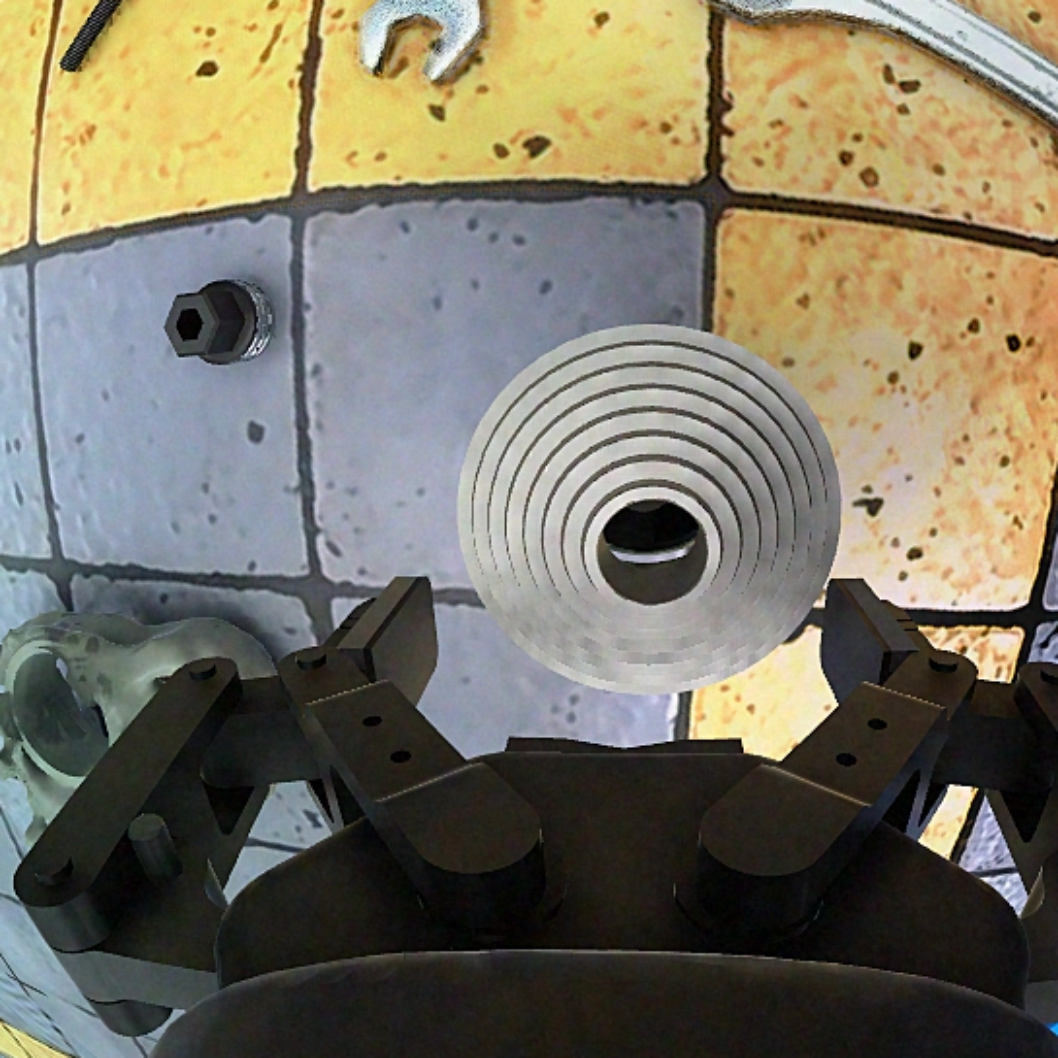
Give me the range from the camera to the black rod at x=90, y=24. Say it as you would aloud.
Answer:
nineteen centimetres
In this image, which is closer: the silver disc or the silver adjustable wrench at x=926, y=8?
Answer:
the silver disc
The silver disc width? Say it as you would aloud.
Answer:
seven centimetres
